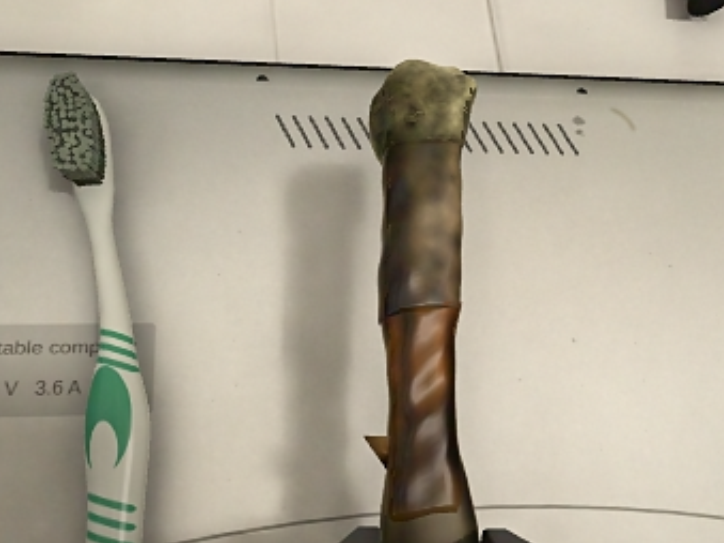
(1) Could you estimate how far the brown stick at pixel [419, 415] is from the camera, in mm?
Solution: roughly 105 millimeters
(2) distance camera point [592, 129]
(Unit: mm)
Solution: roughly 185 millimeters
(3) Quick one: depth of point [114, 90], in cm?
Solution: roughly 17.1 centimeters
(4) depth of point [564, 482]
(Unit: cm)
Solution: roughly 14.5 centimeters
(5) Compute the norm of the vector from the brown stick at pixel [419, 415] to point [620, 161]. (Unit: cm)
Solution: roughly 11.5 centimeters
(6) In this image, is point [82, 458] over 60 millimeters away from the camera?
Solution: yes
